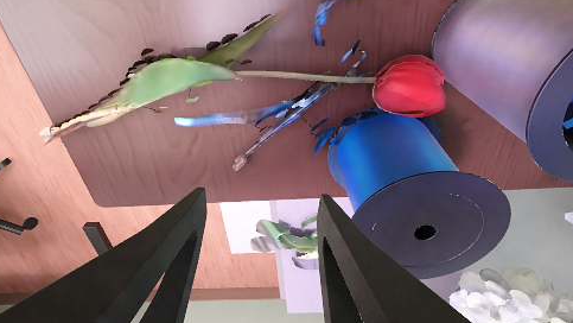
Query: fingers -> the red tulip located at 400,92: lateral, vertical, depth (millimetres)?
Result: I'd say 85 mm right, 5 mm up and 99 mm forward.
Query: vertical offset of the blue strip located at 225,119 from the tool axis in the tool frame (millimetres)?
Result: The TCP, moving up or down in the end effector's frame to center on the blue strip located at 225,119, needs to go 34 mm down.
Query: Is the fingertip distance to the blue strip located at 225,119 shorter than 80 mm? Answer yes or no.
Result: No
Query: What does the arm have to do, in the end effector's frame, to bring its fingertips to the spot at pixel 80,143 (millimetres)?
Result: The fingertips will meet the spot at pixel 80,143 after a gripper-frame move of 172 mm left, 61 mm down and 131 mm forward.
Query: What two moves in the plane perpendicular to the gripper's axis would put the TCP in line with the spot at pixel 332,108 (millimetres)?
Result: The in-plane displacement from the gripper axis to the spot at pixel 332,108 amounts to 49 mm right and 24 mm down.
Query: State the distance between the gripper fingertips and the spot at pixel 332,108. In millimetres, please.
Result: The spot at pixel 332,108 is 143 mm away.
